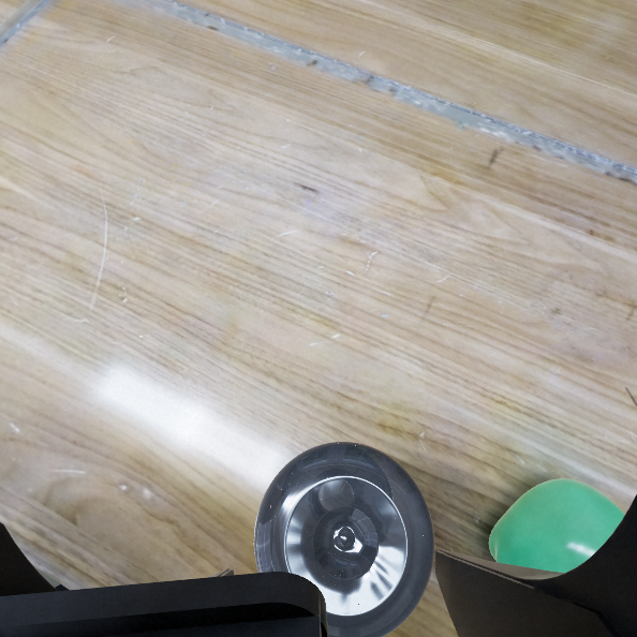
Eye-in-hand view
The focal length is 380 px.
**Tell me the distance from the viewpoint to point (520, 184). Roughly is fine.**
33 centimetres.

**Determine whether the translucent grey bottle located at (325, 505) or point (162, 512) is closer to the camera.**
The translucent grey bottle located at (325, 505).

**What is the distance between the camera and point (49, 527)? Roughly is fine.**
25 centimetres.

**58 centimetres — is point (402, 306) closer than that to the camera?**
Yep.

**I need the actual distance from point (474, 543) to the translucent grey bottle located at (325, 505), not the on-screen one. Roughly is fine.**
17 centimetres.

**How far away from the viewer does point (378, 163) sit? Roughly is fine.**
34 centimetres.

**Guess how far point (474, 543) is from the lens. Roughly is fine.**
24 centimetres.

